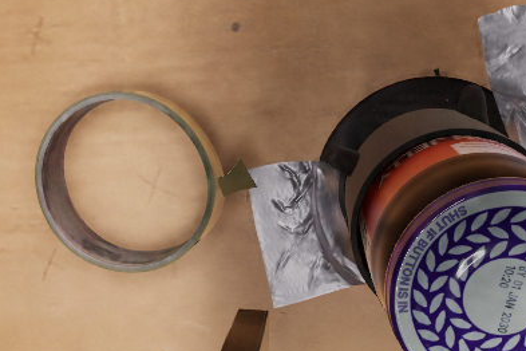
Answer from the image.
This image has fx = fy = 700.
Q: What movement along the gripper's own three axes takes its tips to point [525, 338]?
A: 0.031m right / 0.014m down / 0.031m forward
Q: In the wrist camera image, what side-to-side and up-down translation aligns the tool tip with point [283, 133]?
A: 0.047m left / 0.024m up
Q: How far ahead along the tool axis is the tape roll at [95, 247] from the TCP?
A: Around 0.150m
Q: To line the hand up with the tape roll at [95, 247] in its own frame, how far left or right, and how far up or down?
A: 0.135m left / 0.029m down
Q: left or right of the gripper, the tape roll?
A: Left
